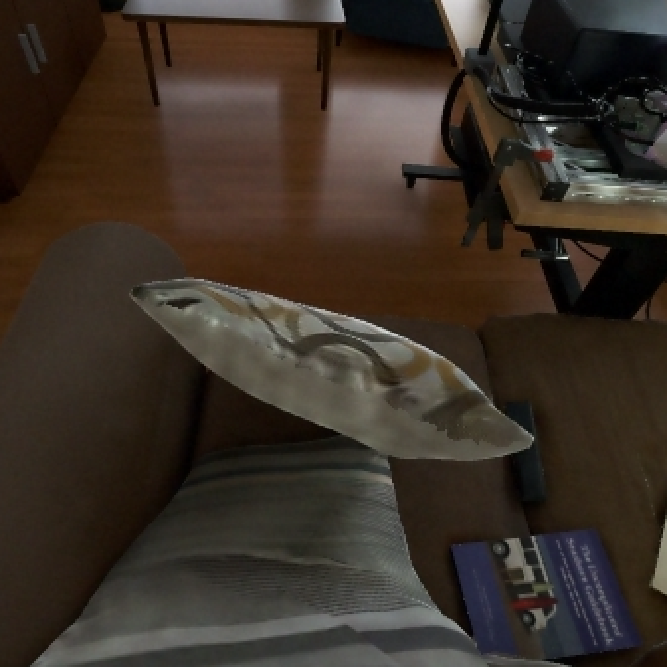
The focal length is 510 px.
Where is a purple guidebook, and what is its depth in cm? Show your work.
Location: (545, 590)
Edge pixels: (464, 607), (619, 585)
Size in pixels = √((619 - 464)² + (607 - 585)²) = 157 px
Actual size ≈ 23.2 cm
Depth = focal length · actual size / size in pixels = 510 · 23.2 / 157 = 75.4 cm
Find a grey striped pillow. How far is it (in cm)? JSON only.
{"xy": [284, 656], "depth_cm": 38.4}
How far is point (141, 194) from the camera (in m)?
2.02
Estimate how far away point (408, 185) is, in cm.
210.8
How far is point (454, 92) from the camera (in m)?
1.28
